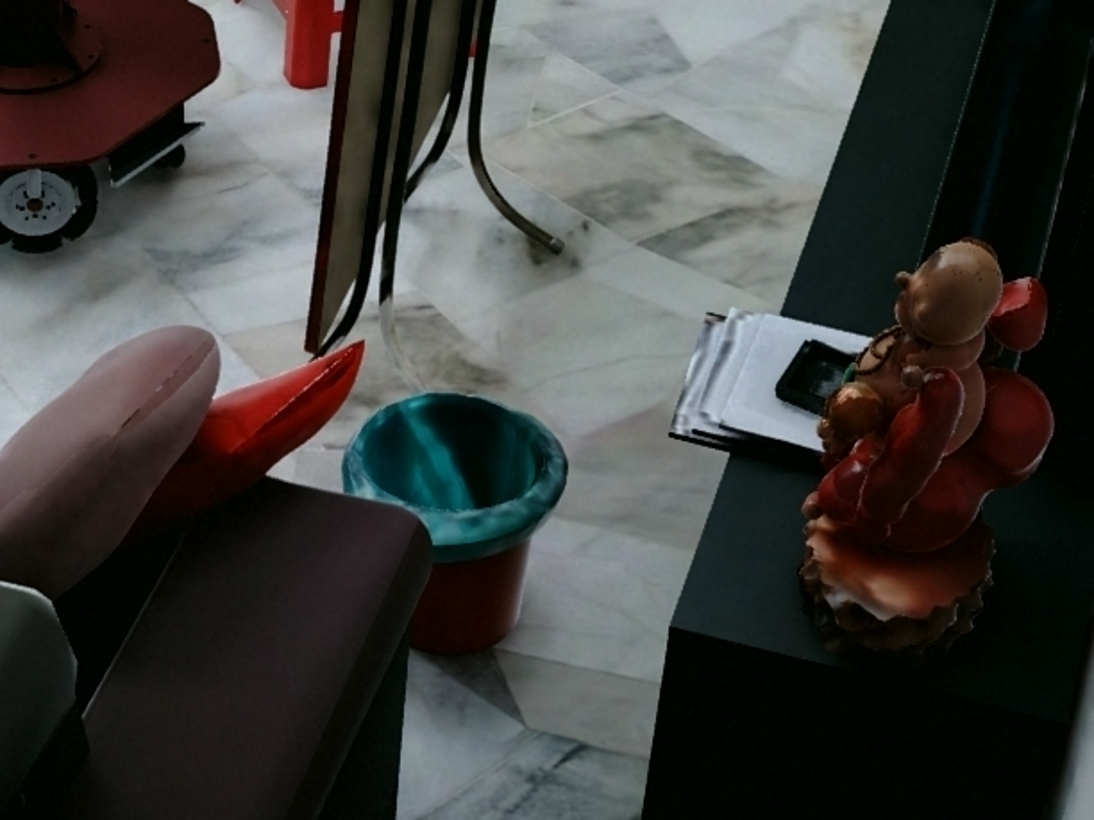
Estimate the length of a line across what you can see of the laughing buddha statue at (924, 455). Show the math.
Actual size: about 45.4 cm
Edges: (847, 651), (999, 266)
Size in pixels = sqrt((999 - 847)^2 + (651 - 266)^2) = 414 px
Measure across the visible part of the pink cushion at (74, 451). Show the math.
Actual size: about 15.7 cm
Edges: (28, 419), (146, 501)
Size in pixels = sqrt((146 - 28)^2 + (501 - 419)^2) = 144 px
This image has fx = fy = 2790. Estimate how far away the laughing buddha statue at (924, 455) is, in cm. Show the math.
Depth = focal length * actual size / size in pixels = 2790 * 45.4 / 414 = 306.0 cm
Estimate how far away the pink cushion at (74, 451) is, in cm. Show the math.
Depth = focal length * actual size / size in pixels = 2790 * 15.7 / 144 = 304.2 cm
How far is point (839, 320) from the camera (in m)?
3.469
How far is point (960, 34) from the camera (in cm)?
396.2
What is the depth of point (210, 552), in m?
3.119
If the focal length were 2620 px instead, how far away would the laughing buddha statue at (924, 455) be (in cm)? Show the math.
Depth = focal length * actual size / size in pixels = 2620 * 45.4 / 414 = 287.3 cm
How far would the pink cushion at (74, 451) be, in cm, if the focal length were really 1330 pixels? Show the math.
Depth = focal length * actual size / size in pixels = 1330 * 15.7 / 144 = 145.0 cm
